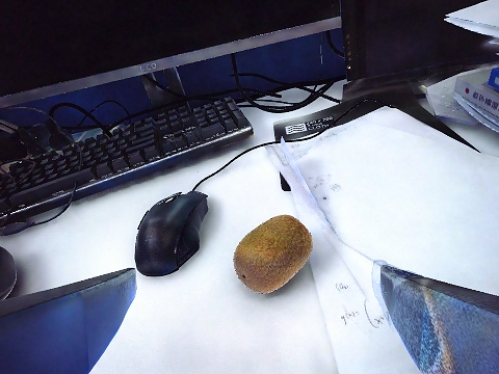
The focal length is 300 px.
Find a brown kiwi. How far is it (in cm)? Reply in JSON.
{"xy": [253, 263], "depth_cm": 22.8}
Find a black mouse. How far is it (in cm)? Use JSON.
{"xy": [181, 221], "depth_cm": 31.0}
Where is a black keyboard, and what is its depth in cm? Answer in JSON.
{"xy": [218, 125], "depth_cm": 46.3}
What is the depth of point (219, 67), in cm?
63.8
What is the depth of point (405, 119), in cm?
45.0
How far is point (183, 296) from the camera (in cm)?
27.2
